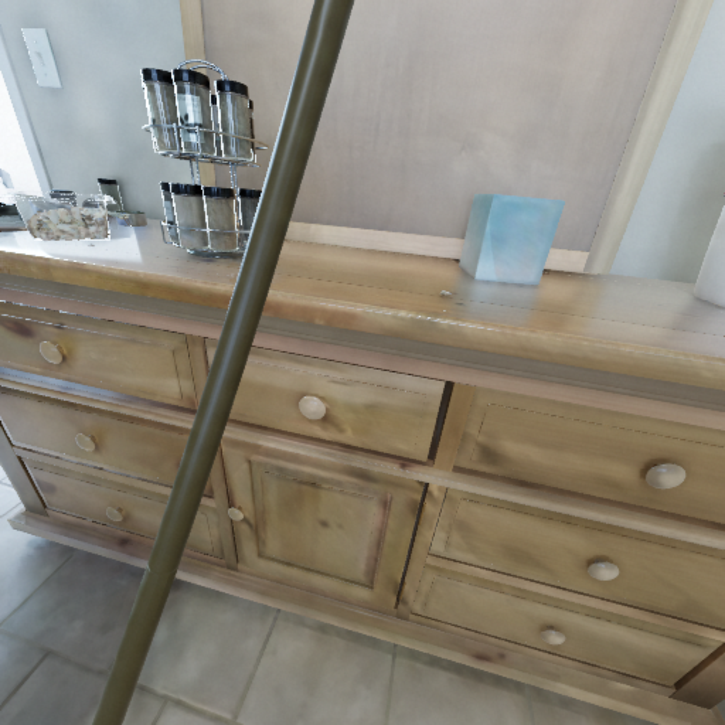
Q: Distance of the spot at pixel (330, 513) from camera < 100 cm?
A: yes
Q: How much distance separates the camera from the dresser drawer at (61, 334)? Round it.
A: 59 cm
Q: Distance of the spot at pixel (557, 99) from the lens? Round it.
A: 58 cm
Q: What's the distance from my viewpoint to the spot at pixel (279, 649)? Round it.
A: 79 cm
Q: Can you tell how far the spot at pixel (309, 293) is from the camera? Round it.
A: 41 cm
